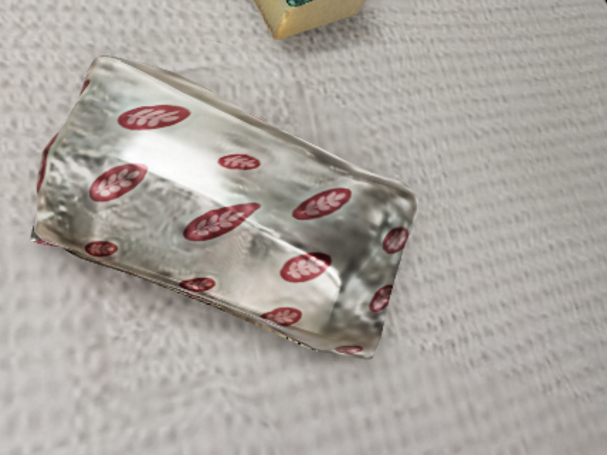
- Looking at this picture, how long is the silver foil package at pixel (117, 182)? [centimeters] Leave out the unit.
= 14.3
- The silver foil package at pixel (117, 182): how wide? [centimeters] Leave out the unit.
= 8.0
- How far from the camera would you say the silver foil package at pixel (117, 182) is? [centimeters] Leave out the unit.
= 11.4
